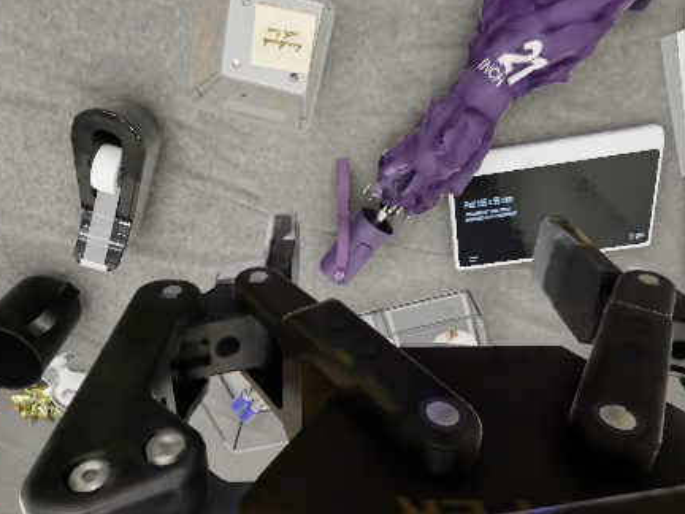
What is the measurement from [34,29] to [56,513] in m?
0.501

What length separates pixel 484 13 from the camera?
0.395 m

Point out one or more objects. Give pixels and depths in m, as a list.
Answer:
- clear box (218,32): 0.421 m
- black tape dispenser (116,221): 0.488 m
- purple umbrella (524,24): 0.372 m

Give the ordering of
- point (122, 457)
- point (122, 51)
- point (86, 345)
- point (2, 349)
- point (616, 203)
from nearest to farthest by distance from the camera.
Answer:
point (122, 457) → point (122, 51) → point (616, 203) → point (2, 349) → point (86, 345)

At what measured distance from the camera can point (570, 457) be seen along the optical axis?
0.077m

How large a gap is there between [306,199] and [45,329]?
0.939 ft

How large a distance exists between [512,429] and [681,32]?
1.594ft

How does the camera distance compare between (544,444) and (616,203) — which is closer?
(544,444)

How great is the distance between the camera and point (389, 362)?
85 millimetres

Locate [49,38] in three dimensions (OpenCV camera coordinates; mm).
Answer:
(-258, -192, 448)

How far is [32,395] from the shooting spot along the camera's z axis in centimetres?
65.1

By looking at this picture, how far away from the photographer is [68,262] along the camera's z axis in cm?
57.1

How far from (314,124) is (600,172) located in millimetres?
269

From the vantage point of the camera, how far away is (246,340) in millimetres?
117

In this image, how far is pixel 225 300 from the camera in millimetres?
119

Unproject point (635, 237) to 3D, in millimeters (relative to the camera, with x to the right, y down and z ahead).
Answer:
(289, -20, 519)

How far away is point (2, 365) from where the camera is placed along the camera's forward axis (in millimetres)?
542

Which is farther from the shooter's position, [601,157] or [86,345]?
[86,345]
